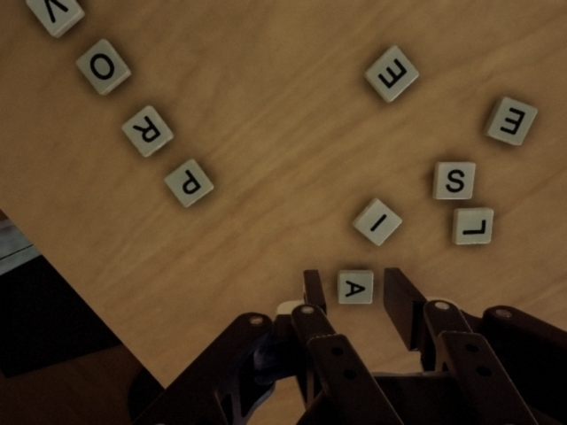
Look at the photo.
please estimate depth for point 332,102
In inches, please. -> Looks like 6.5 in.
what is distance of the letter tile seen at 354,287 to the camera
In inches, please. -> Approximately 7.2 in.
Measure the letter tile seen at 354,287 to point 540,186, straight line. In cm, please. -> About 10.9 cm, straight-line.
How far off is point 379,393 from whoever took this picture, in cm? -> It's roughly 7.6 cm from the lens.
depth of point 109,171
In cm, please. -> Close to 17.5 cm.
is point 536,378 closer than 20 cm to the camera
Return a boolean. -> True
